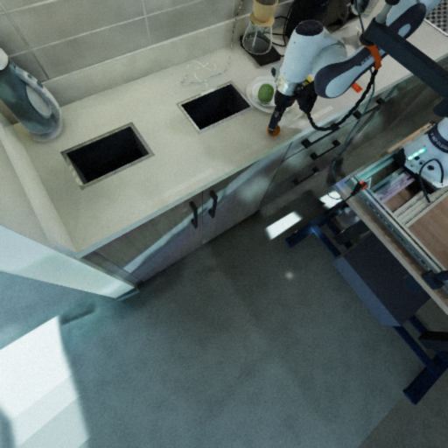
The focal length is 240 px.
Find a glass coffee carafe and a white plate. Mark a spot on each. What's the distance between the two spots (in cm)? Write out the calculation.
Glass coffee carafe: pixel (254, 43), depth ≈ 108.3 cm
White plate: pixel (262, 108), depth ≈ 101.6 cm
Gap in the image plane ≈ 32.5 cm
Depth gap = 108.3 - 101.6 = 6.7 cm
Straight-line distance = √(gap in the image plane² + depth gap²) = √(32.5² + 6.7²) = 33.2 cm
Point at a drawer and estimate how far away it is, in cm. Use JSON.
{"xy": [286, 186], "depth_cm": 171.9}
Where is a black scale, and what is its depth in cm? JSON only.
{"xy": [262, 61], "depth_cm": 111.0}
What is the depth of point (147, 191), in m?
0.852
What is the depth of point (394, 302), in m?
1.377
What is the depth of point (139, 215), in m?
0.816
